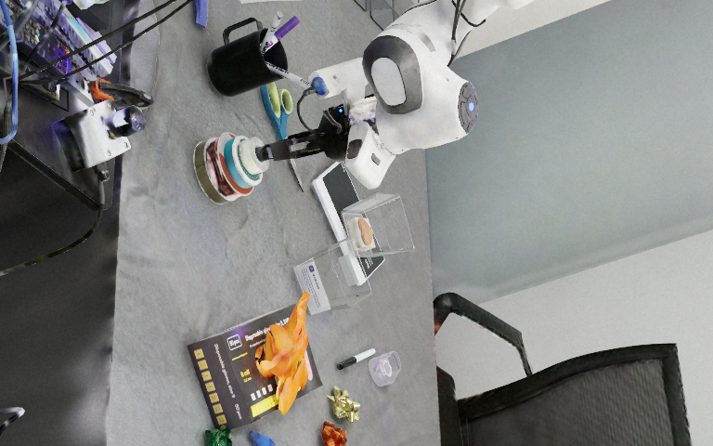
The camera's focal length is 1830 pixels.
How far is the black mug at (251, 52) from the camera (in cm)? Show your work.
Real size ≈ 12.4 cm
Opposite edges: (207, 69), (281, 42)
Apparent size = √((281 - 207)² + (69 - 42)²) = 79 px
Depth = focal length · real size / apparent size = 1830 · 12.4 / 79 = 287.2 cm
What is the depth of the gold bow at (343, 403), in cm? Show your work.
Real size ≈ 5.4 cm
Opposite edges: (334, 394), (357, 419)
Apparent size = √((357 - 334)² + (419 - 394)²) = 34 px
Depth = focal length · real size / apparent size = 1830 · 5.4 / 34 = 290.6 cm
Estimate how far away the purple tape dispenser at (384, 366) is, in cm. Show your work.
Real size ≈ 4.9 cm
Opposite edges: (381, 355), (390, 383)
Apparent size = √((390 - 381)² + (383 - 355)²) = 29 px
Depth = focal length · real size / apparent size = 1830 · 4.9 / 29 = 309.2 cm
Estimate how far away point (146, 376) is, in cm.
242.6
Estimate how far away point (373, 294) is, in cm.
311.5
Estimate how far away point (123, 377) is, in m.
2.380
